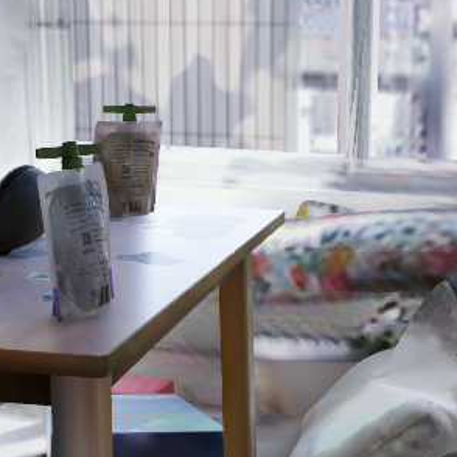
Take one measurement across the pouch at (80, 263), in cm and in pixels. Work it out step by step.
Actual size ≈ 11.2 cm
Edges: (70, 169), (86, 316)
Size in pixels = √((86 - 70)² + (316 - 169)²) = 148 px
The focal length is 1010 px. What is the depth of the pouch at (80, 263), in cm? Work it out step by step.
Distance from the camera = focal length × actual size / size in pixels = 1010 × 11.2 / 148 = 76.4 cm
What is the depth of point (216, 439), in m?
1.76
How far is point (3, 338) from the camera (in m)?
0.71
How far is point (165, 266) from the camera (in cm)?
94.0
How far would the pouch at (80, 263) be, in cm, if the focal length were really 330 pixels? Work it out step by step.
Distance from the camera = focal length × actual size / size in pixels = 330 × 11.2 / 148 = 25.0 cm
